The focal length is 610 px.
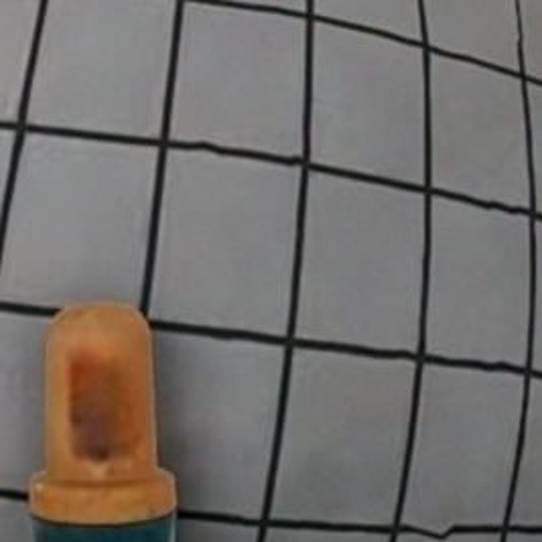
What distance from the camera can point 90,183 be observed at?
147 millimetres

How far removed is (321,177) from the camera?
0.536 feet

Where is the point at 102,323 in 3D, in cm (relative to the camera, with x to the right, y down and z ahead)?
(-3.3, 1.0, 11.6)

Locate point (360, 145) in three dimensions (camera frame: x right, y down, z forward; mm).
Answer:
(26, -35, 168)

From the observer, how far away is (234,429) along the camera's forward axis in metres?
0.149

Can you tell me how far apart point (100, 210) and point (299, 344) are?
6.1cm

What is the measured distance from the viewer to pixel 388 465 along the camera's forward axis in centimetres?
15.7

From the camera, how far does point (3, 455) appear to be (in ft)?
0.438

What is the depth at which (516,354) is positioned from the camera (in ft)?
0.559

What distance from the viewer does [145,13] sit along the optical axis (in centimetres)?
15.8

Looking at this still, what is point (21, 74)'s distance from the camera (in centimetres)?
14.5

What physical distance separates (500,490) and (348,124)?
114mm

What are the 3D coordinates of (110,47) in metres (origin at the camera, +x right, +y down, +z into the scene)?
(-0.041, -0.061, 0.154)

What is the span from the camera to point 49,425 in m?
0.115
